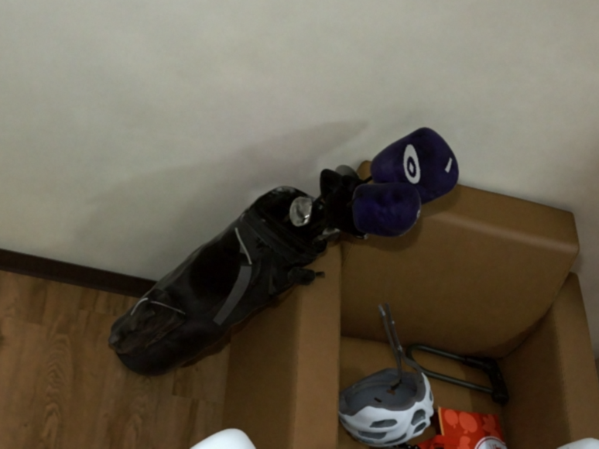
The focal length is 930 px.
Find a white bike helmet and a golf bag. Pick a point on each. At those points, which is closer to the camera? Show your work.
White bike helmet: pixel (413, 410), depth: about 202.2 cm
Golf bag: pixel (162, 330), depth: about 242.6 cm
Depths: 202.2 < 242.6
Closer: white bike helmet
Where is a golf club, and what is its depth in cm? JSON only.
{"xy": [299, 204], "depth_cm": 203.3}
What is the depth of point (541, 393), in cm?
225.2
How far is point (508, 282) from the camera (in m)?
2.247
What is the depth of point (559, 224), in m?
2.262
